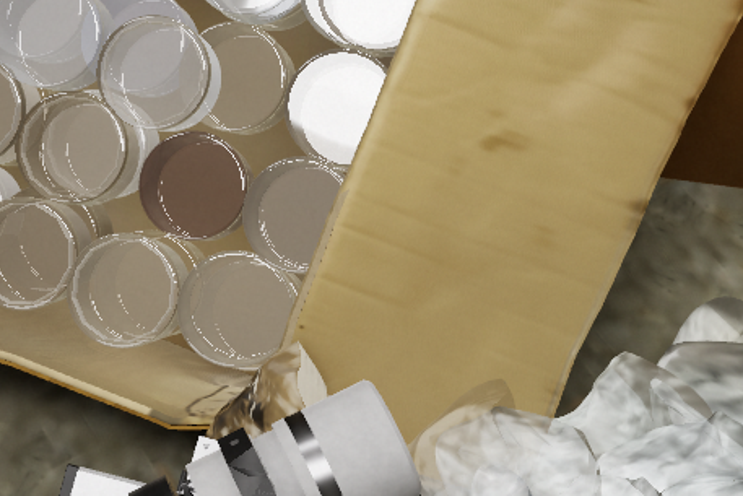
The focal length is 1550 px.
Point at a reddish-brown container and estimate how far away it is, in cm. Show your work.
Position in the image: (194, 191)
Opposite edges: (180, 238), (208, 133)
Size in pixels = sqrt((208 - 180)^2 + (238 - 133)^2) = 109 px
True size: about 9.3 cm
Depth = focal length * true size / size in pixels = 1550 * 9.3 / 109 = 132.2 cm
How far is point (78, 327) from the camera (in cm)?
132.5
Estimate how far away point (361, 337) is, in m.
1.108
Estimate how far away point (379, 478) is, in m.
0.649
